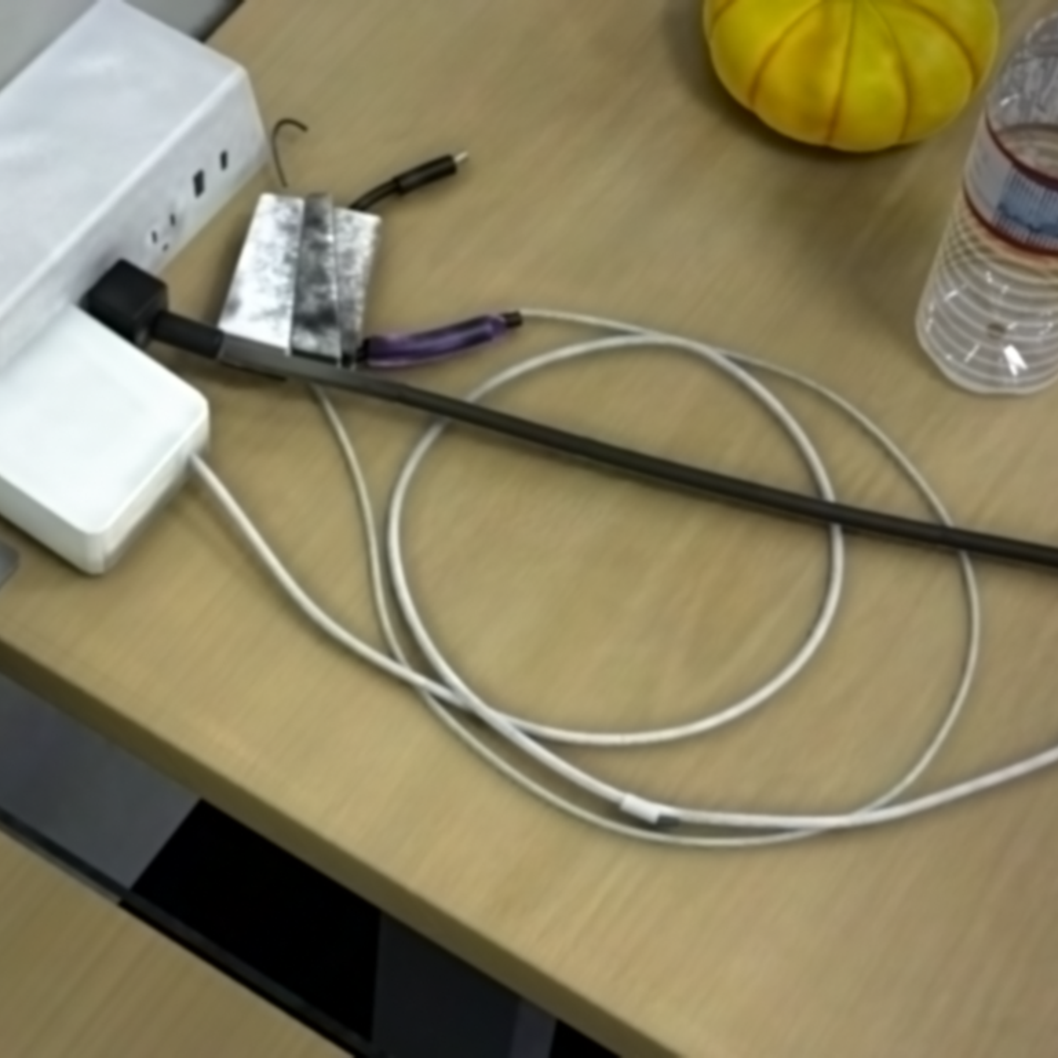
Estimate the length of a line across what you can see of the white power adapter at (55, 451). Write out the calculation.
True size: about 8.0 cm
Endpoints: (9, 519), (130, 345)
Size in the image = sqrt((130 - 9)^2 + (519 - 345)^2) = 212 px
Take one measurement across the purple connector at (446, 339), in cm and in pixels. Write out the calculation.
True size: about 6.4 cm
Endpoints: (368, 353), (522, 326)
Size in the image = sqrt((522 - 368)^2 + (353 - 326)^2) = 156 px
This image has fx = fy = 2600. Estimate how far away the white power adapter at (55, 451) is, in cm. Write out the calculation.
Distance from the camera = focal length * true size / size in the image = 2600 * 8.0 / 212 = 98.1 cm
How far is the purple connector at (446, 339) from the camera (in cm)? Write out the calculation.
Distance from the camera = focal length * true size / size in the image = 2600 * 6.4 / 156 = 106.7 cm
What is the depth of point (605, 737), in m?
0.923
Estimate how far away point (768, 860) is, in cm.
90.4
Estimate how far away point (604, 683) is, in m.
0.940
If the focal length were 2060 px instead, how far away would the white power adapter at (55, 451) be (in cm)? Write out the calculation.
Distance from the camera = focal length * true size / size in the image = 2060 * 8.0 / 212 = 77.7 cm
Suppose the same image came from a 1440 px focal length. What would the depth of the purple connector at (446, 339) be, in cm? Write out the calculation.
Distance from the camera = focal length * true size / size in the image = 1440 * 6.4 / 156 = 59.1 cm
